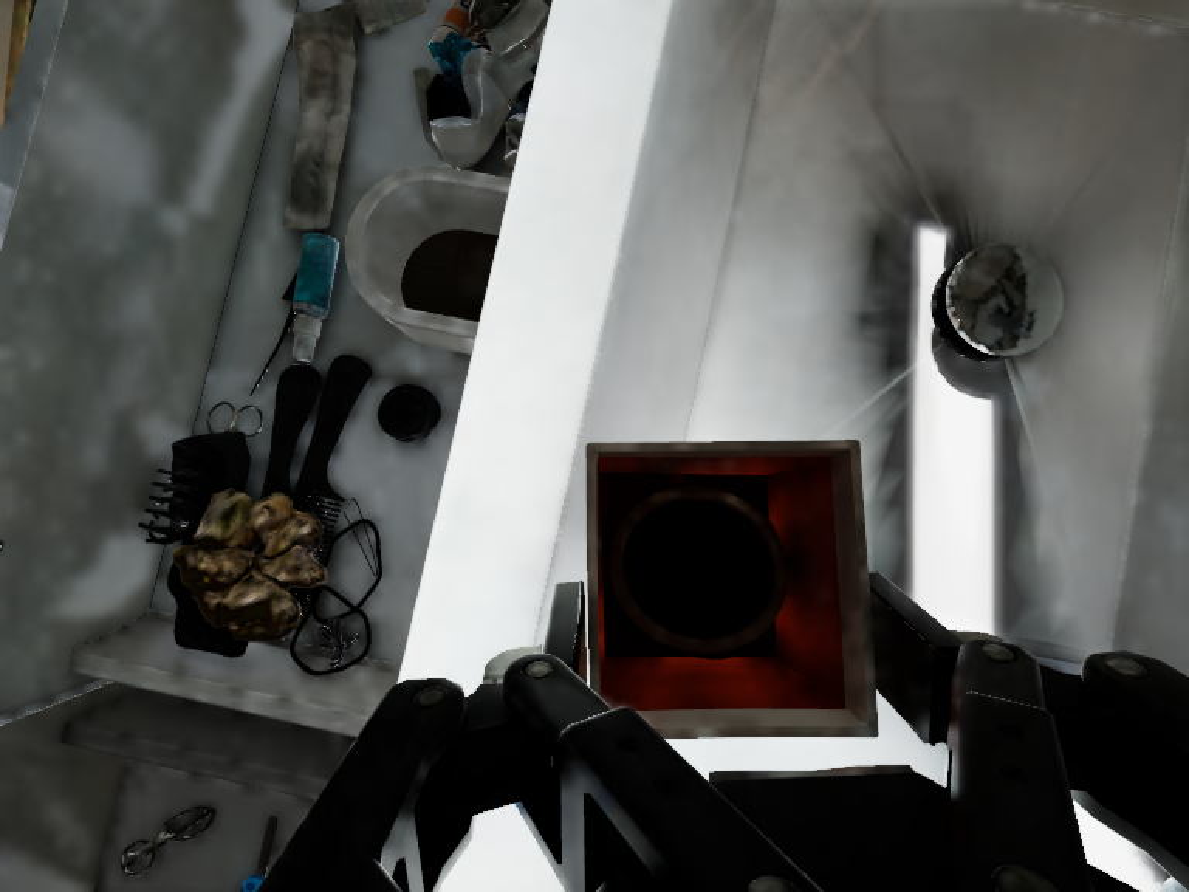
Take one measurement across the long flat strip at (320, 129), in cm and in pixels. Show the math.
Real size ≈ 18.4 cm
Edge pixels: (316, 228), (326, 7)
Size in the image = √((326 − 316)² + (228 − 7)²) = 221 px
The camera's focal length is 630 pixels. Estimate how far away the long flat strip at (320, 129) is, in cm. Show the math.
Distance from the camera = focal length × real size ÷ size in the image = 630 × 18.4 ÷ 221 = 52.5 cm
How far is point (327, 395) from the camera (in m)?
0.523
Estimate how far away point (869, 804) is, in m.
0.085
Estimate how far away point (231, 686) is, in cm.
44.5
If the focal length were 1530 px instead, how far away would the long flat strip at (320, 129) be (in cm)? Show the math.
Distance from the camera = focal length × real size ÷ size in the image = 1530 × 18.4 ÷ 221 = 127.4 cm
